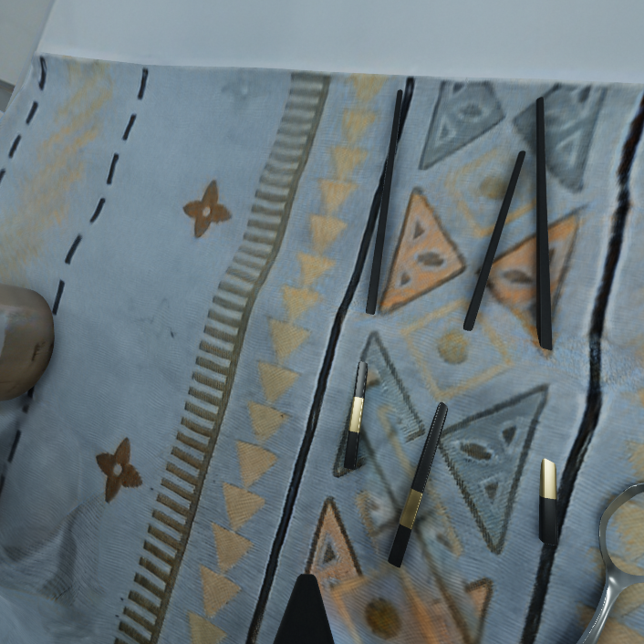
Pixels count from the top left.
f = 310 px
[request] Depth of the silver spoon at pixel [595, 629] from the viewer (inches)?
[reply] 5.4 inches.
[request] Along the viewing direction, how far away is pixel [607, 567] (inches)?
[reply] 5.6 inches.
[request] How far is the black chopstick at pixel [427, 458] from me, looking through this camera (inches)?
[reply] 6.6 inches.
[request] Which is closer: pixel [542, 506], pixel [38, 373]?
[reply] Pixel [542, 506].
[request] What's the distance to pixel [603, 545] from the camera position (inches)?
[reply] 5.7 inches.
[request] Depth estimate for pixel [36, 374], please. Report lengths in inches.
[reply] 9.4 inches.
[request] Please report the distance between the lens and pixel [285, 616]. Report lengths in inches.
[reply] 2.7 inches.
